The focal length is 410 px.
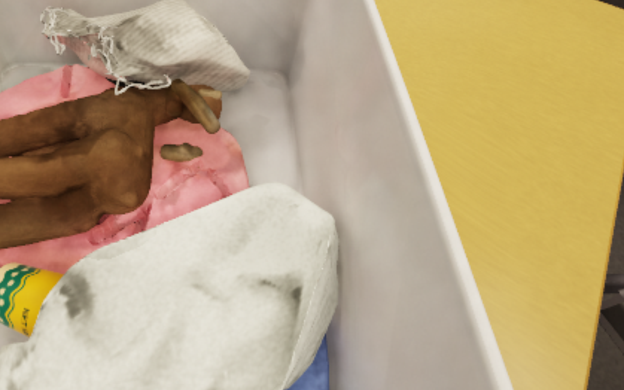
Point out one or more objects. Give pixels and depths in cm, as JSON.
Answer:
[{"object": "brown plush toy", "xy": [88, 151], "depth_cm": 22.7}, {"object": "white cloth", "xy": [191, 296], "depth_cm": 22.8}]

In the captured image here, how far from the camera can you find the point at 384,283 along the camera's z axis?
0.19 metres

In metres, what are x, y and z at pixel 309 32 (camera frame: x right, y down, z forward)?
(-0.005, -0.129, 0.322)

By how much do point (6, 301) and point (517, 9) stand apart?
1.975 feet

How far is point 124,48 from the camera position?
10.01 inches

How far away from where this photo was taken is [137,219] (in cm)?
26.8

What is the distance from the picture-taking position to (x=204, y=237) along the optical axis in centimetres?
23.8

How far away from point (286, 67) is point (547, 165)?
242 millimetres

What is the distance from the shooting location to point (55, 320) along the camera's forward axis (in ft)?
0.61

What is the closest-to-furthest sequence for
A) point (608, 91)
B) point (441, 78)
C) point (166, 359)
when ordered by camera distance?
1. point (166, 359)
2. point (441, 78)
3. point (608, 91)

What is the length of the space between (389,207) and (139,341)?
0.14 metres

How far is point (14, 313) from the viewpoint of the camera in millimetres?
201

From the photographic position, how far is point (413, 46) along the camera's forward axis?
18.40 inches

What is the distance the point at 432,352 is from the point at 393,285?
3.3 cm

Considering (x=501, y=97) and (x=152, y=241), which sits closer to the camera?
(x=152, y=241)

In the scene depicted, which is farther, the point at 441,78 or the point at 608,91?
the point at 608,91

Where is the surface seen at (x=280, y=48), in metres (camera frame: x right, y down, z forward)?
(-0.032, -0.137, 0.375)

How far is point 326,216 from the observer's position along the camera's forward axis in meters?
0.25
